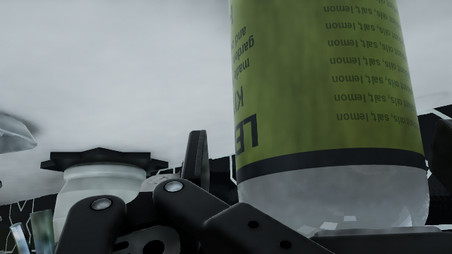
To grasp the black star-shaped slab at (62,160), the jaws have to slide left.
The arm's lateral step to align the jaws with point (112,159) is 7 inches left.
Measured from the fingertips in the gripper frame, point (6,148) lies 10 inches left, 5 inches down and 9 inches forward.
